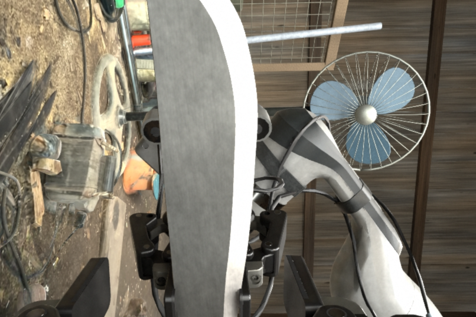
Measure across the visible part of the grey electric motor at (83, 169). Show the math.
Real span ≈ 23.2 cm
Edges: (74, 227), (91, 124)
Apparent span = sqrt((91 - 74)^2 + (227 - 124)^2) = 104 px
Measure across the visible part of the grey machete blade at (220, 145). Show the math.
Real span ≈ 5.7 cm
Edges: (161, 152), (256, 142)
Apparent span = sqrt((256 - 161)^2 + (152 - 142)^2) = 96 px
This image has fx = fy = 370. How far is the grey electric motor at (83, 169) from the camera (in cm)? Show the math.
Depth = focal length * real span / apparent span = 370 * 23.2 / 104 = 82.5 cm
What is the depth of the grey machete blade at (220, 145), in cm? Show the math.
Depth = focal length * real span / apparent span = 370 * 5.7 / 96 = 22.0 cm
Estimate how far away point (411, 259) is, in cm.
40.4
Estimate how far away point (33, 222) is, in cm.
76.4
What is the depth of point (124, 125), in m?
1.50
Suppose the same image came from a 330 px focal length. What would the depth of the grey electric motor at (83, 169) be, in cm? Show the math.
Depth = focal length * real span / apparent span = 330 * 23.2 / 104 = 73.6 cm
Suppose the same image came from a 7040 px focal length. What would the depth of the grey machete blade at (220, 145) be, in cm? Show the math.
Depth = focal length * real span / apparent span = 7040 * 5.7 / 96 = 418.0 cm
